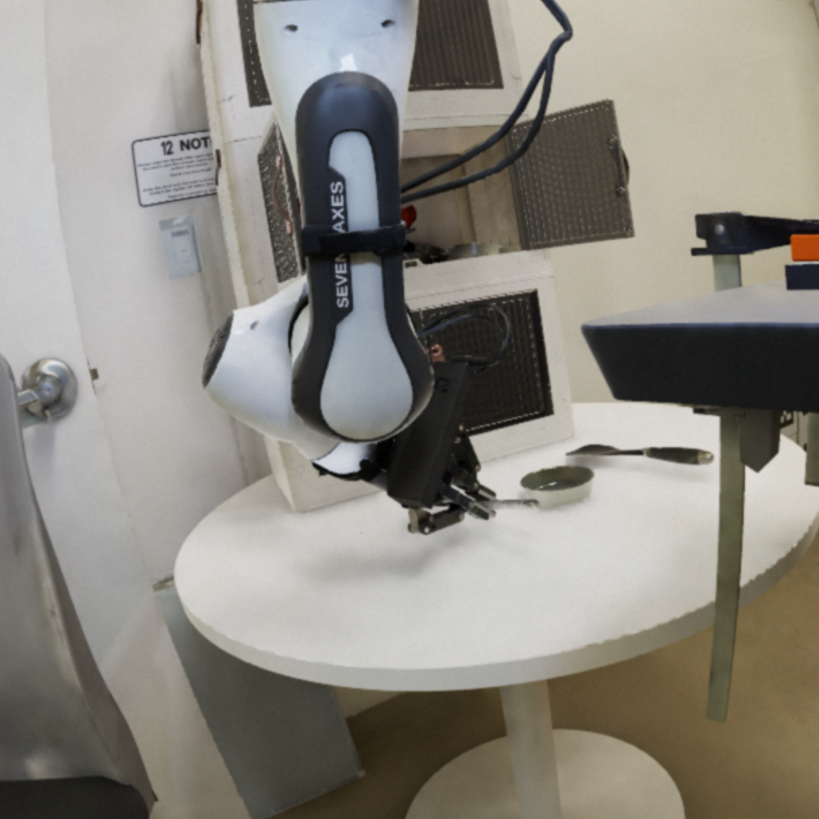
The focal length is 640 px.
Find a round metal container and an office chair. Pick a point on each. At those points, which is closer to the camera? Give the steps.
Round metal container: pixel (558, 488), depth ≈ 84.0 cm
Office chair: pixel (34, 815), depth ≈ 64.7 cm
Compare the depths: 64.7 < 84.0
Answer: office chair
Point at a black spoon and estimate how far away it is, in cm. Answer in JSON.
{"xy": [668, 454], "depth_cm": 81.9}
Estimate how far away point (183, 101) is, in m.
0.972
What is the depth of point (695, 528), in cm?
66.0
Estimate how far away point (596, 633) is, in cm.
50.8
